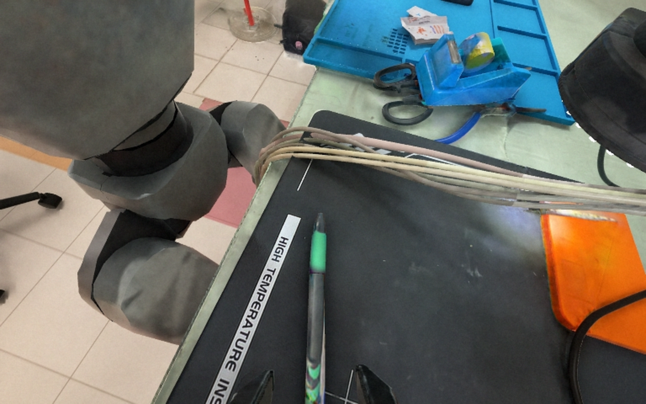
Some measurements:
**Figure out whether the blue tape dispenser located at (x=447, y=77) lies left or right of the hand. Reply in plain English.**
Relative to the gripper, the blue tape dispenser located at (x=447, y=77) is on the right.

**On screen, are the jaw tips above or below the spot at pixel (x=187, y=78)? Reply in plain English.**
In the image, the jaw tips are below the spot at pixel (x=187, y=78).

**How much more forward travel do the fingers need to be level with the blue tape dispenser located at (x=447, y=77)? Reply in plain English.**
Measured along the approach axis, the fingertips are short of the blue tape dispenser located at (x=447, y=77) by 6 in.

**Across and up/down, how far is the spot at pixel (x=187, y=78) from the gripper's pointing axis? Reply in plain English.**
In the gripper frame, pointing the fingers straight at the spot at pixel (x=187, y=78) calls for a shift of 5 in to the left and 6 in up.

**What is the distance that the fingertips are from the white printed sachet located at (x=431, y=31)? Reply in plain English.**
Distance from the fingertips to the white printed sachet located at (x=431, y=31): 15 in.

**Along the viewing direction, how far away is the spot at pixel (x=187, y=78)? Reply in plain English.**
The camera is separated from the spot at pixel (x=187, y=78) by 9 in.

